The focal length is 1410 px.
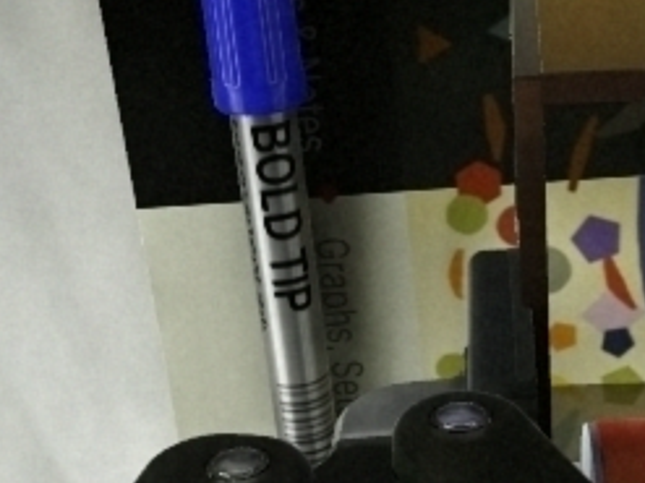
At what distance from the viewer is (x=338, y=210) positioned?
32.0 centimetres

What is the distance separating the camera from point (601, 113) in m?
0.304

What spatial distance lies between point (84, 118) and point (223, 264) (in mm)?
52

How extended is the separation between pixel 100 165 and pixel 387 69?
0.083m

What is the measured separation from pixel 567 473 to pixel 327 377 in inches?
8.55

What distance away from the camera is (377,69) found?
306mm

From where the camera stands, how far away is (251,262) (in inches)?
12.36

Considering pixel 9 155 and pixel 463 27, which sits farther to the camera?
pixel 9 155

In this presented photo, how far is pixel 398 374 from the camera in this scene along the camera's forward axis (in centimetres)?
33.4

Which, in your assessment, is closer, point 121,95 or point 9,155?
point 121,95

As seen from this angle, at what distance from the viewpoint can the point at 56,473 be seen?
1.267 ft

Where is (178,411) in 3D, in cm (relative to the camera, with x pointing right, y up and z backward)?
(-3.4, -4.1, -34.3)

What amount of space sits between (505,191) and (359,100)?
38 mm

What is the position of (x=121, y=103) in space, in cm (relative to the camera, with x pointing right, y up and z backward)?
(-4.3, 3.0, -31.6)

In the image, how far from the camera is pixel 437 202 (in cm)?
31.6

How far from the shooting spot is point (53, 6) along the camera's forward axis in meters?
0.338

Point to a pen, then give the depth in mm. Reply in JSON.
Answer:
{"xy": [246, 30], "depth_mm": 287}
